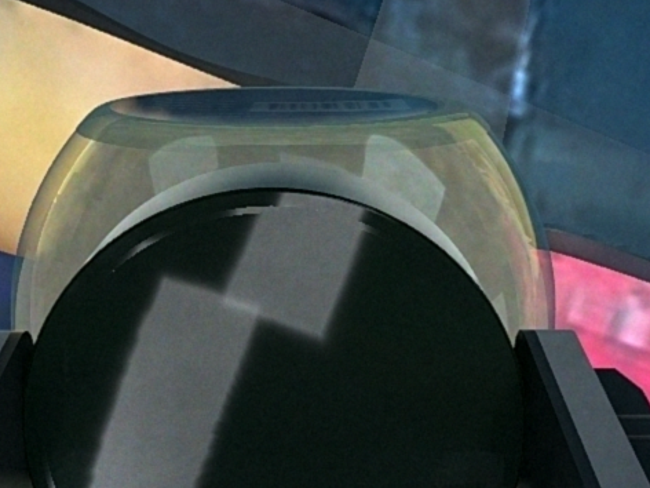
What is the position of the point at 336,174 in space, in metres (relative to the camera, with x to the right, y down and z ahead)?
(0.002, -0.009, 0.135)

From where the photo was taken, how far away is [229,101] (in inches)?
7.25

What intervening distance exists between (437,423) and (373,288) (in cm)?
2.0

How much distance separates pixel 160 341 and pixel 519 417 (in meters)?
0.046

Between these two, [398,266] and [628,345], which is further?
[628,345]

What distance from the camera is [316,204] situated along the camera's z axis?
120mm

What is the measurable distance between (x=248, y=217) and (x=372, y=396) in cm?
2.8

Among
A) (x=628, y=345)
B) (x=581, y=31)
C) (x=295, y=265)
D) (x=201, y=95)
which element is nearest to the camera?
(x=295, y=265)

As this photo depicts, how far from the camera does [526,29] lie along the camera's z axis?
28.7cm

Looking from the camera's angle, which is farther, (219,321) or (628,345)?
(628,345)

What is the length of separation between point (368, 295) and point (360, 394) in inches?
0.52

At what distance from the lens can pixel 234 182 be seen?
125 millimetres

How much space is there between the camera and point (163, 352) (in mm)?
125

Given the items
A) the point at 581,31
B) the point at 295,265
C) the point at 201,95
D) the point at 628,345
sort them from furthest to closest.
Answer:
1. the point at 628,345
2. the point at 581,31
3. the point at 201,95
4. the point at 295,265

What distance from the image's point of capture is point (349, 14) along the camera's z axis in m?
0.284

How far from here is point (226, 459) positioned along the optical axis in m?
0.129

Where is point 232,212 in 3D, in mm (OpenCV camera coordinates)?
(-11, -4, 121)

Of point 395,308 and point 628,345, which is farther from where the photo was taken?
point 628,345

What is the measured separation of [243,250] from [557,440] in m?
0.042

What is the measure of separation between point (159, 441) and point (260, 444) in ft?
0.043

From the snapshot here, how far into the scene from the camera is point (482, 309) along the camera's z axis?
124mm

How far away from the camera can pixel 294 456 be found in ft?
0.423

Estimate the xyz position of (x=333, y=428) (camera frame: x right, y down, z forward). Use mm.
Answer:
(1, 23, 128)
